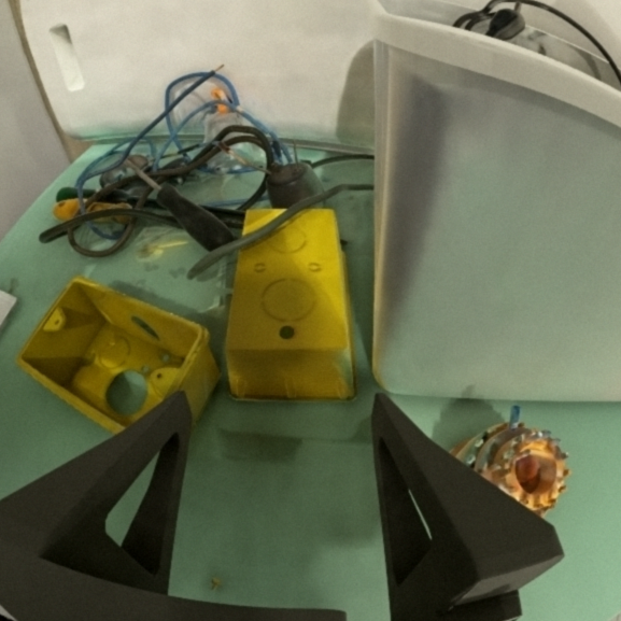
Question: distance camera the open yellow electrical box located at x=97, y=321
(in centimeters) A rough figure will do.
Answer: 20 cm, roughly.

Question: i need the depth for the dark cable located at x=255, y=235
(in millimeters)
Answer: 178 mm or so.

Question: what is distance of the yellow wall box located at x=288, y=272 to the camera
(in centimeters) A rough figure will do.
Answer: Close to 18 cm.

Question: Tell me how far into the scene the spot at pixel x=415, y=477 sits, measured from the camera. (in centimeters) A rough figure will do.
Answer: Roughly 7 cm.

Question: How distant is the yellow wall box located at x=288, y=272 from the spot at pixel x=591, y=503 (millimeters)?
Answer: About 233 mm apart.

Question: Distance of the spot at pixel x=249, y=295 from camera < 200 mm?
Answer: yes

